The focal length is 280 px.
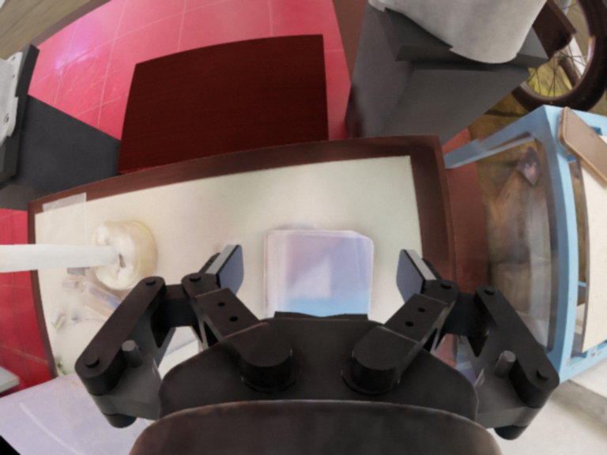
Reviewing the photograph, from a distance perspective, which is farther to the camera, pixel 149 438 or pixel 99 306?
pixel 99 306

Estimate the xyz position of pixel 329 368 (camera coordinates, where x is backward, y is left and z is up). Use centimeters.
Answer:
(-6.6, -0.7, -3.6)

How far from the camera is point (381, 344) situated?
63 mm

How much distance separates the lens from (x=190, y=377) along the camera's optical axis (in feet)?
0.20

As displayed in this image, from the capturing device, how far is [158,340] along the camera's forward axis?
0.10 m

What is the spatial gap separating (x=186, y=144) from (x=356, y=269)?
37.0 centimetres

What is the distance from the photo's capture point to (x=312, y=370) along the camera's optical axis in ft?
0.21

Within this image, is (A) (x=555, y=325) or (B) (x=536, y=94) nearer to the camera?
(A) (x=555, y=325)

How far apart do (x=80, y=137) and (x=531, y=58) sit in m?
0.64

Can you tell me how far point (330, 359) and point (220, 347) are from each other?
3.1 cm

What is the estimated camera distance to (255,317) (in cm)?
7.7

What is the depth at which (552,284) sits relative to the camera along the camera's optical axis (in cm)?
35.0

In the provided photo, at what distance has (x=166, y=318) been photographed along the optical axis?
0.10 meters

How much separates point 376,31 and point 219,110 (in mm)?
277

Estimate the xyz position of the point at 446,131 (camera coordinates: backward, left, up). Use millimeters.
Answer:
(-370, -213, 143)

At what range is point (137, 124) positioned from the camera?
436 millimetres

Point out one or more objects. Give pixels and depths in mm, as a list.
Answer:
- candle holder [118, 246]: 185 mm
- gold phone [596, 153]: 287 mm
